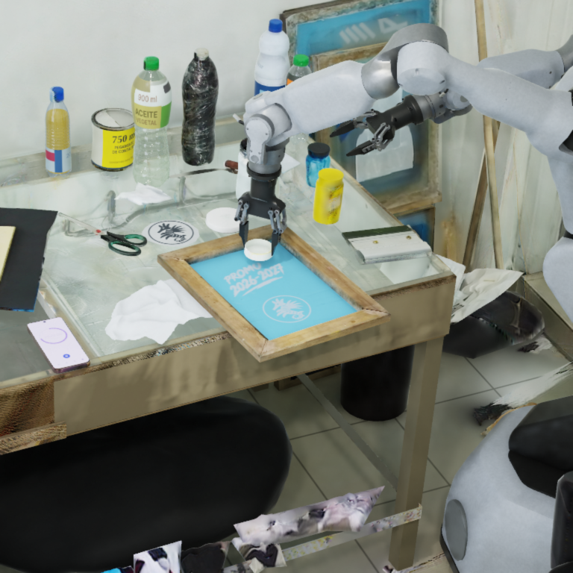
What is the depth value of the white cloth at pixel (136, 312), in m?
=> 3.23 m
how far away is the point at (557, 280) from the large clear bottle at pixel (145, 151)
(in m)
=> 0.91 m
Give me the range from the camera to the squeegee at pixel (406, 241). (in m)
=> 3.51 m
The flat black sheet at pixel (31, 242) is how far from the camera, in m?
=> 3.43 m
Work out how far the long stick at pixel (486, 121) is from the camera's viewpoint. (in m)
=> 4.30 m
